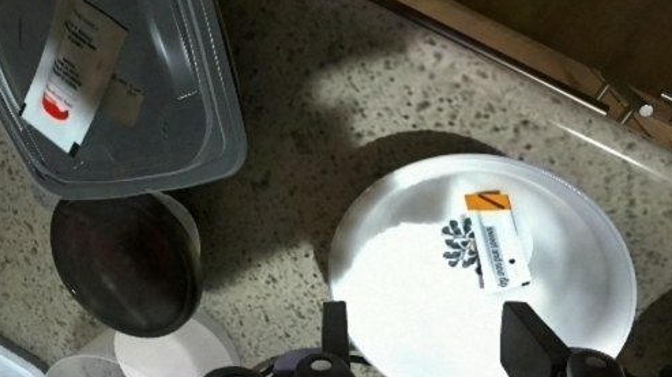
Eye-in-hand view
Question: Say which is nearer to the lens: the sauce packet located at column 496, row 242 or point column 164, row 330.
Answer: The sauce packet located at column 496, row 242 is the nearer one.

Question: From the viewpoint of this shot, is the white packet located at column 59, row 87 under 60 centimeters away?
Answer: yep

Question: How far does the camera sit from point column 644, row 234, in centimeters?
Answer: Approximately 28.4 centimeters.

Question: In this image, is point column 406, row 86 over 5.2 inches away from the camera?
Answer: yep

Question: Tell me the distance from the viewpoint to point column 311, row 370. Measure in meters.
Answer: Approximately 0.115 meters.

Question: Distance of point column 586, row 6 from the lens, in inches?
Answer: Roughly 39.1 inches.

